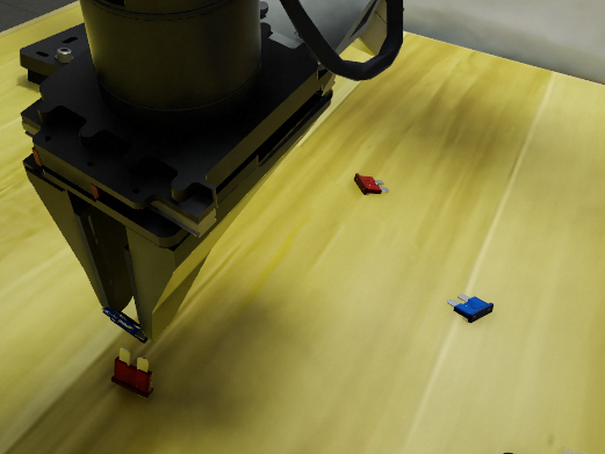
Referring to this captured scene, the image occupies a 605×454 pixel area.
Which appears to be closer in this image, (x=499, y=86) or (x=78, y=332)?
(x=78, y=332)

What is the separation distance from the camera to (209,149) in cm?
27.1

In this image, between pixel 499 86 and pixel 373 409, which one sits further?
pixel 499 86

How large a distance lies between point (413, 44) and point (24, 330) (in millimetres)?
522

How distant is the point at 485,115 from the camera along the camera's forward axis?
68.0cm

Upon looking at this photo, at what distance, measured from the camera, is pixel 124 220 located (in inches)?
10.85

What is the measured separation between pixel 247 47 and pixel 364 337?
0.198 m

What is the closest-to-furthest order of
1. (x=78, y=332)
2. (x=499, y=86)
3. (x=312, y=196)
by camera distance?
1. (x=78, y=332)
2. (x=312, y=196)
3. (x=499, y=86)

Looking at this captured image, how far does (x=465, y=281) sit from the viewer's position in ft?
1.564

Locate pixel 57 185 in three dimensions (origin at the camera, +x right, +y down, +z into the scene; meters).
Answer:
(-0.086, -0.015, 0.292)

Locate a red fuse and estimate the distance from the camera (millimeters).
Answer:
[138, 381], 362 millimeters

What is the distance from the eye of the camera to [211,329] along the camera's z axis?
16.10 inches

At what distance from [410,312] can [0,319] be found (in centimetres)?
20.6

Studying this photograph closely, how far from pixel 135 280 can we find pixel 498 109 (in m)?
0.462

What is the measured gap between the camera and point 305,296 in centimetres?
44.2

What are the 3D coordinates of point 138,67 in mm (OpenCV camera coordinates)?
(-50, -49, 255)

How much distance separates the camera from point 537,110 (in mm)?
704

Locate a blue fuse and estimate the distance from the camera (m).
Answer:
(130, 323), 0.336 m

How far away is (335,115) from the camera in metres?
0.638
